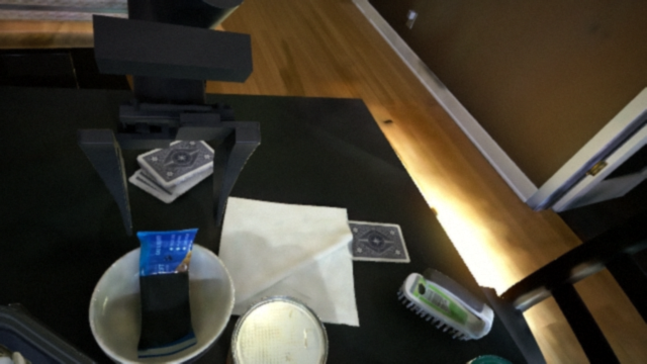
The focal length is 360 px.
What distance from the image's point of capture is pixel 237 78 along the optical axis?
0.25 metres

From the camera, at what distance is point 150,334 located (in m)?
0.32

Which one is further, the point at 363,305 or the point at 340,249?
the point at 340,249

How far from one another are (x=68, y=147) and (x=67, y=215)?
0.11 metres

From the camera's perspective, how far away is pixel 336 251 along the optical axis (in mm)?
458

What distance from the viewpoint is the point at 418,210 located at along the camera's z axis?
568mm

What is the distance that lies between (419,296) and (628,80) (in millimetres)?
1711

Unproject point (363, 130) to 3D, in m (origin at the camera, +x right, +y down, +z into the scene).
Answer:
(0.074, -0.095, 0.671)

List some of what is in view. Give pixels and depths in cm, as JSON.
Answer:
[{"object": "packet", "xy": [156, 306], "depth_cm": 32.7}, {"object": "scrub brush", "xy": [421, 292], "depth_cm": 43.2}, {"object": "playing card", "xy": [377, 245], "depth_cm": 49.6}]

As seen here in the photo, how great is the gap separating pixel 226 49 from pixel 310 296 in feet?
0.94

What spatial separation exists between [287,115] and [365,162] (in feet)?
0.53

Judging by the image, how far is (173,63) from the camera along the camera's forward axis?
0.719 ft

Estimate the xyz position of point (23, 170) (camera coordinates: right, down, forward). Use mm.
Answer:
(-353, -14, 424)

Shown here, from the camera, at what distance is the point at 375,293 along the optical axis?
447 millimetres

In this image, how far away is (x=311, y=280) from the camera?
0.43 metres

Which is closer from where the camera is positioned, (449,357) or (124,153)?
(449,357)

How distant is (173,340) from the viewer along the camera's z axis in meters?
0.33

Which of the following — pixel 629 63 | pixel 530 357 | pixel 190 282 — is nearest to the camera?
pixel 190 282
